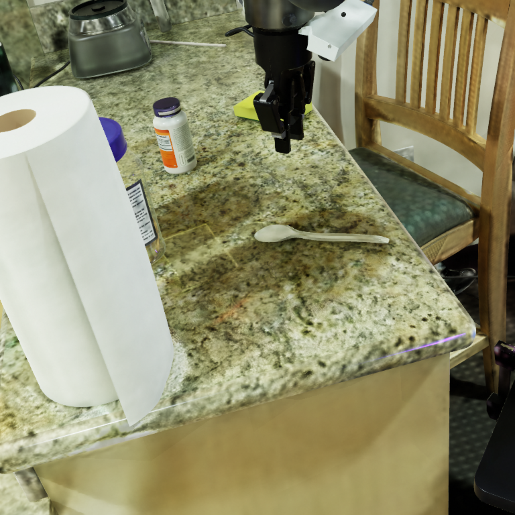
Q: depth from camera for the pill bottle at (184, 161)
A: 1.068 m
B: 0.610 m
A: A
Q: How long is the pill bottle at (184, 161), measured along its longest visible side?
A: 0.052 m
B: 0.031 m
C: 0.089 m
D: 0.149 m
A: C
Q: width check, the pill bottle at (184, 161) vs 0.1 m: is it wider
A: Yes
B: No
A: B
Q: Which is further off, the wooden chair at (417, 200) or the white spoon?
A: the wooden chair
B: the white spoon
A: A
